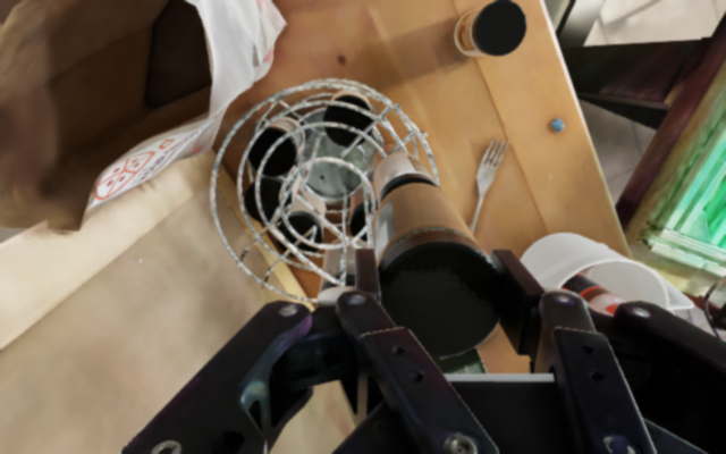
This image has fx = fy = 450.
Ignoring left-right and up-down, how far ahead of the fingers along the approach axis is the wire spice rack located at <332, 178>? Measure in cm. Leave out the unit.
34.1
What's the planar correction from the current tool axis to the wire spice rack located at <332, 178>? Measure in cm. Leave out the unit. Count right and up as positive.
(-5.5, -4.7)
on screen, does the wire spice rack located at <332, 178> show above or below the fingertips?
above
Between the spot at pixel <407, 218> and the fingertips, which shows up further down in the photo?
the fingertips
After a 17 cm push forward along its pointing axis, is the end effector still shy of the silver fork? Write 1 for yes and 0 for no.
1
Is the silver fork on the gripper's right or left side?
right
